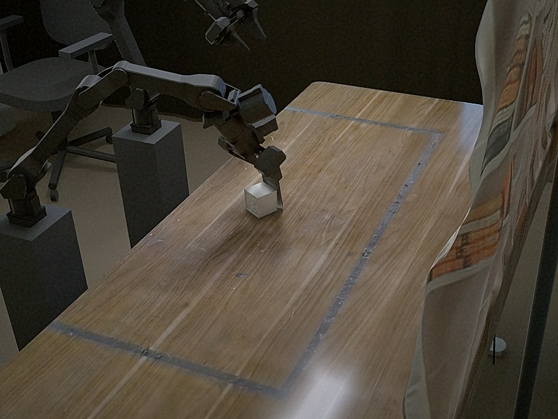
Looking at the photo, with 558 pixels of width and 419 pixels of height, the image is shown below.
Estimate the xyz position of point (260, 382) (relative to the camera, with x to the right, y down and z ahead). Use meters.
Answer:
(-0.032, 0.293, 1.303)

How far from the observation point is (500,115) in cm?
85.8

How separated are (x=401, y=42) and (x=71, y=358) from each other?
2.540 meters

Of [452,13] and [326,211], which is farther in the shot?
[452,13]

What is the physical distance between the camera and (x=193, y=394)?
1.286m

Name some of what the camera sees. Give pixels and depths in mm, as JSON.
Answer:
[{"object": "white cube", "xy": [258, 195], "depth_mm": 1727}]

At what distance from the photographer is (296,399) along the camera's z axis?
1268mm

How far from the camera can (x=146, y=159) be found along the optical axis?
6.977 feet

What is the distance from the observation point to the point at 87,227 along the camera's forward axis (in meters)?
3.360

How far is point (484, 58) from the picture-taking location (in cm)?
73.8

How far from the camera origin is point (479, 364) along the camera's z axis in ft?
4.951

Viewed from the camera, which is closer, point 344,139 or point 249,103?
point 249,103

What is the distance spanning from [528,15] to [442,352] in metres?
0.446

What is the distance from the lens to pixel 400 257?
1.594 metres

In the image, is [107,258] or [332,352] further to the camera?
[107,258]

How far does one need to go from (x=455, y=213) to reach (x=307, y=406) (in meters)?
0.665

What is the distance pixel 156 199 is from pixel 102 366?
892 mm

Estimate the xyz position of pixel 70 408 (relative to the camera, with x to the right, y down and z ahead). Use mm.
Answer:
(-343, 328, 1270)
